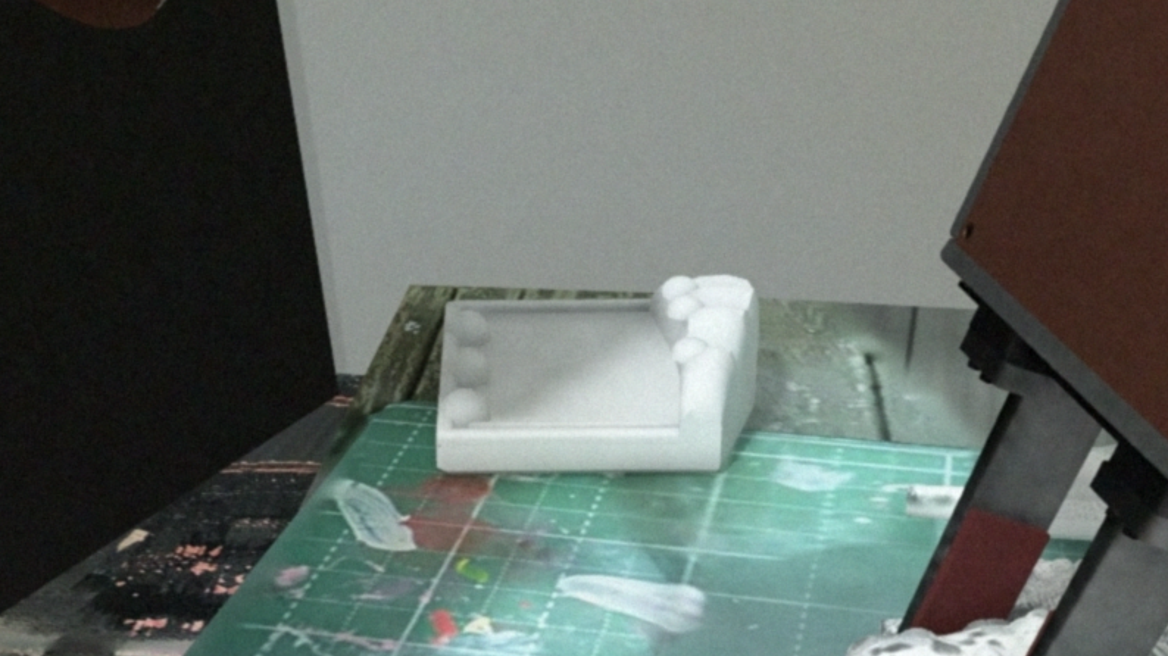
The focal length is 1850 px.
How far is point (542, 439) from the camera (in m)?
0.626
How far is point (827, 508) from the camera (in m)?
0.610
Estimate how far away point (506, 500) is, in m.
0.619
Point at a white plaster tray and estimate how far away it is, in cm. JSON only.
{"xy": [703, 346], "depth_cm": 63.3}
